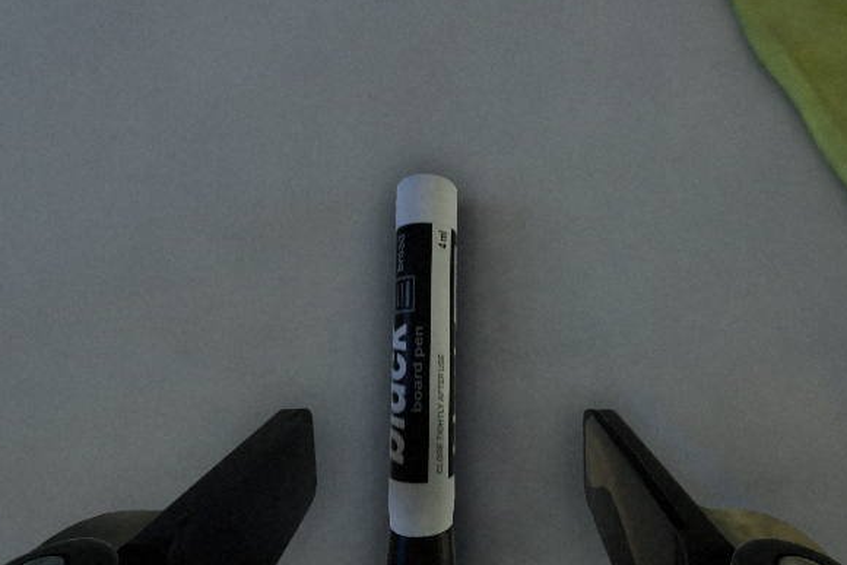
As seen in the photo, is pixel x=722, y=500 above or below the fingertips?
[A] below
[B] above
[A]
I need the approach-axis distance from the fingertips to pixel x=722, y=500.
1.1 cm.
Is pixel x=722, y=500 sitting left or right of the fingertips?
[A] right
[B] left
[A]
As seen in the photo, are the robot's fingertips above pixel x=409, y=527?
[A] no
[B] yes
[B]
